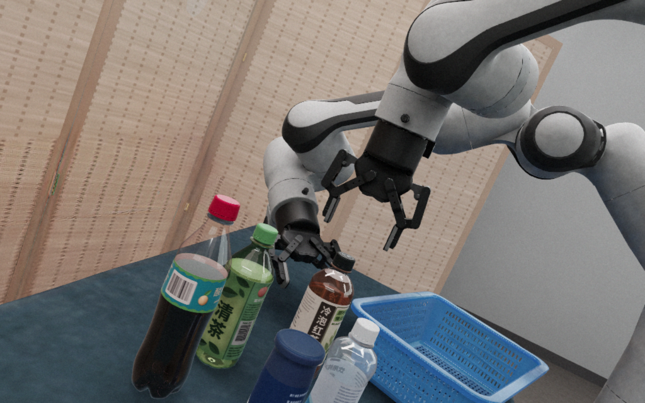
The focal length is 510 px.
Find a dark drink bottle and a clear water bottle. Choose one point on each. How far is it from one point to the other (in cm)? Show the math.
Dark drink bottle: pixel (171, 325), depth ≈ 55.8 cm
Clear water bottle: pixel (344, 385), depth ≈ 58.4 cm
Gap across the image ≈ 20.3 cm
Depth gap = 58.4 − 55.8 = 2.6 cm
Straight-line distance = √(gap across the image² + depth gap²) = √(20.3² + 2.6²) = 20.5 cm
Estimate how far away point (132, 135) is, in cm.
147.8
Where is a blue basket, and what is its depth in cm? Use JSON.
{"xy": [433, 308], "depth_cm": 107.4}
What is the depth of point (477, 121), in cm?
85.6
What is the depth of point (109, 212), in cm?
153.3
